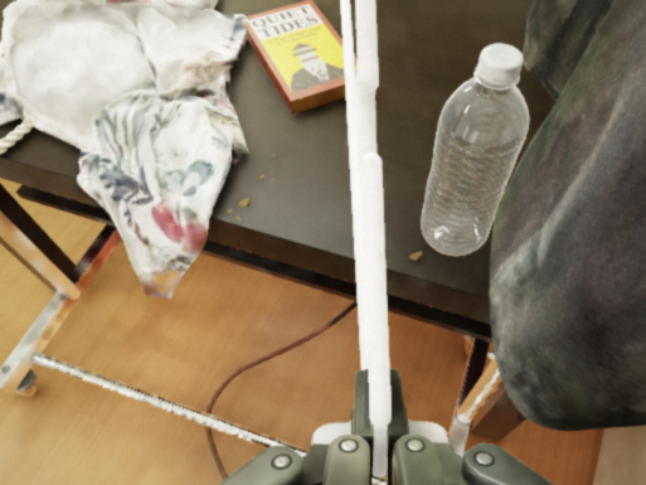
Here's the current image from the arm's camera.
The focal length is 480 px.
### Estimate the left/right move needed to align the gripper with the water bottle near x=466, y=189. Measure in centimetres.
Right 7.8 centimeters.

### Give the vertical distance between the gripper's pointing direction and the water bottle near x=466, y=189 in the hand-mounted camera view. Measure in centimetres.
Up 2.8 centimeters.

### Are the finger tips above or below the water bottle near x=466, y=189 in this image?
Below.

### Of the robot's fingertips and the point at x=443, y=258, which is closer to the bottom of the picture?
The robot's fingertips.

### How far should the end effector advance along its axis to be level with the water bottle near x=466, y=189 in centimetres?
23.0 centimeters.

